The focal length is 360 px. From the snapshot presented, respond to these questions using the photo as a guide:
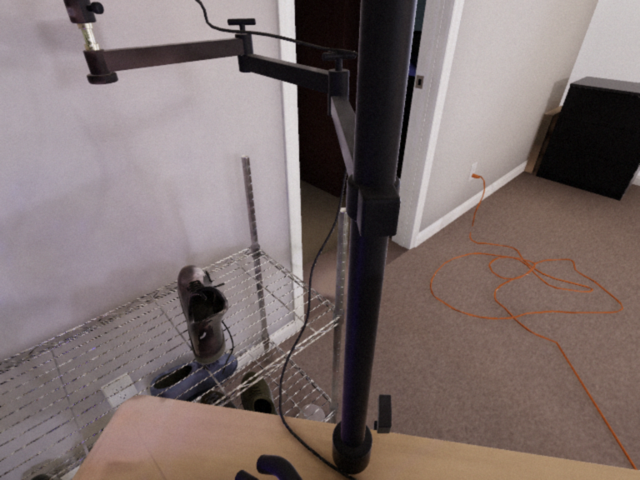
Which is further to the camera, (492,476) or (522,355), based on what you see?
(522,355)

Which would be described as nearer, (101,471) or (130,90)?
(101,471)

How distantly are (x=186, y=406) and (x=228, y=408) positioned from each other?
0.062 metres

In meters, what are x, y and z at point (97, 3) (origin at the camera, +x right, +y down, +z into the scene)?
(-0.254, -0.270, 0.406)

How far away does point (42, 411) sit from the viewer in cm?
93.1

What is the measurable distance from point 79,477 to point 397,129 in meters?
0.540

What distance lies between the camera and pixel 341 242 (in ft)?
2.521

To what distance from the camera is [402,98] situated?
0.657 ft

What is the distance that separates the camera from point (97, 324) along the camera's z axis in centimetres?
90.0

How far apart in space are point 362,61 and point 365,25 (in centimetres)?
1.7

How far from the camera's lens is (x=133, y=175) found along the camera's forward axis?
844 mm

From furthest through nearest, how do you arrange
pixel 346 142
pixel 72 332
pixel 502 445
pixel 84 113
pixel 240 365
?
pixel 240 365
pixel 502 445
pixel 72 332
pixel 84 113
pixel 346 142

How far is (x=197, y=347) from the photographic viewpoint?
748mm

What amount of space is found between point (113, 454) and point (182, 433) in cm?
8.5

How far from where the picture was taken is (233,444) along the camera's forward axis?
464mm

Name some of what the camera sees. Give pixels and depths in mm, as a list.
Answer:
- dark sneaker (205,333): 732 mm
- wire shoe rack (250,208): 1044 mm

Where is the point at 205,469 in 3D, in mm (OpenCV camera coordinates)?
(-142, 284, 440)

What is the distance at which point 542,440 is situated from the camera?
3.985 feet
